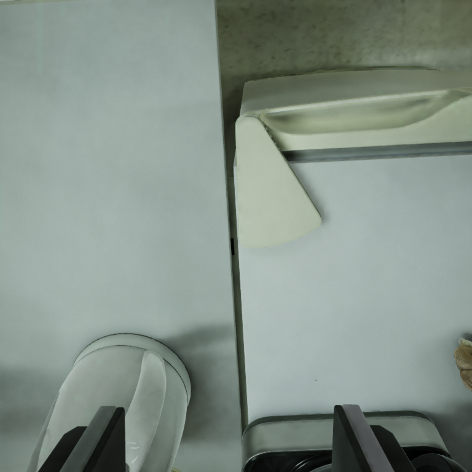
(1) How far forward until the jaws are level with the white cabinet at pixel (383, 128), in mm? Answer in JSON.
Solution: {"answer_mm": 279}
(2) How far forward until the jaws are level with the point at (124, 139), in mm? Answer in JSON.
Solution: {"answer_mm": 416}
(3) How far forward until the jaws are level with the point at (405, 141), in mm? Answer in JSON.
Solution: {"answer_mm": 278}
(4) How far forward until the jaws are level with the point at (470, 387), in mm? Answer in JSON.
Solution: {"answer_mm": 282}
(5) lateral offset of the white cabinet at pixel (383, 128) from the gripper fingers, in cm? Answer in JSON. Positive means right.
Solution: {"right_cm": 12.5}
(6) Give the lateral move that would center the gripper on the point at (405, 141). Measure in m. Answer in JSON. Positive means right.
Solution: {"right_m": 0.144}
